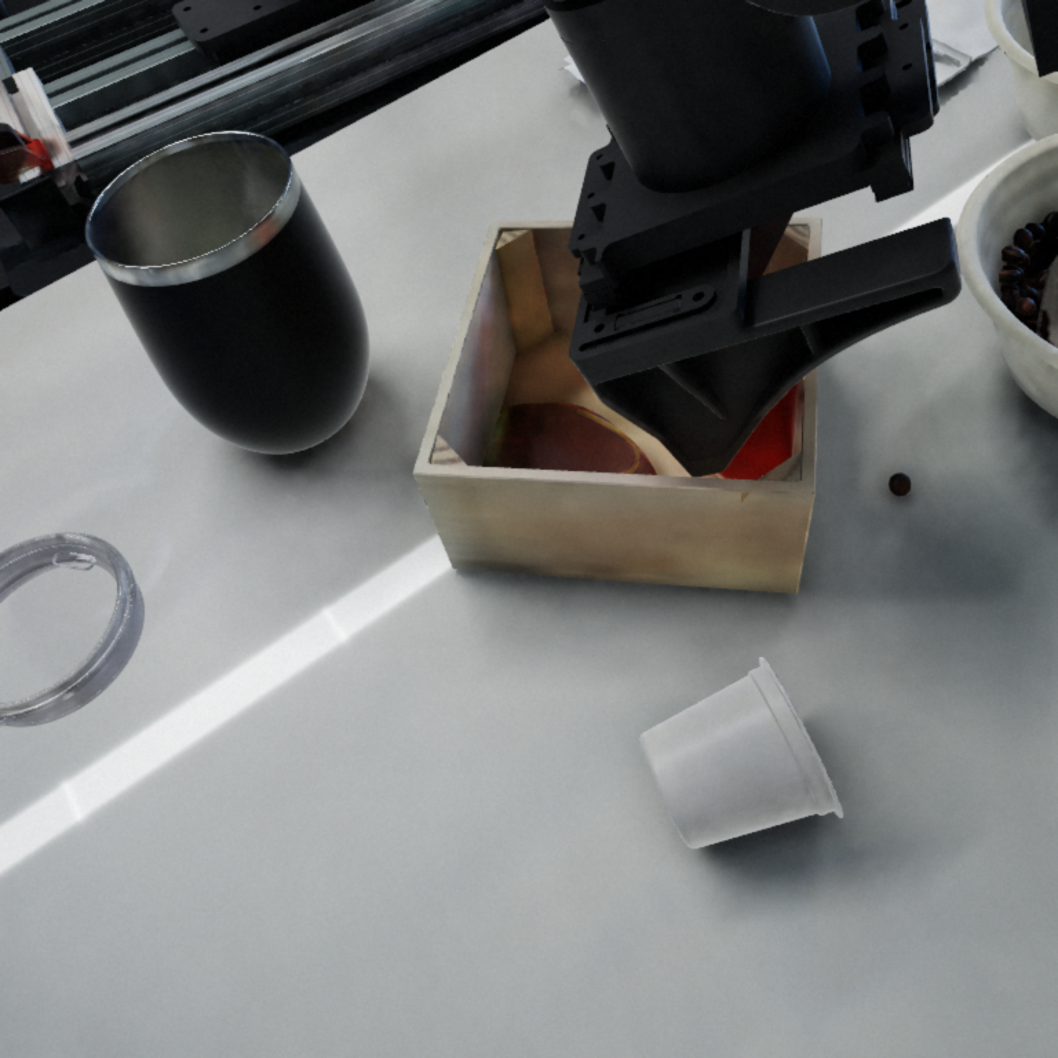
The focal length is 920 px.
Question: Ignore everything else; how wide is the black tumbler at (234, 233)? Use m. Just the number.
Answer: 0.082

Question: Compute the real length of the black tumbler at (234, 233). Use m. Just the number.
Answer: 0.128

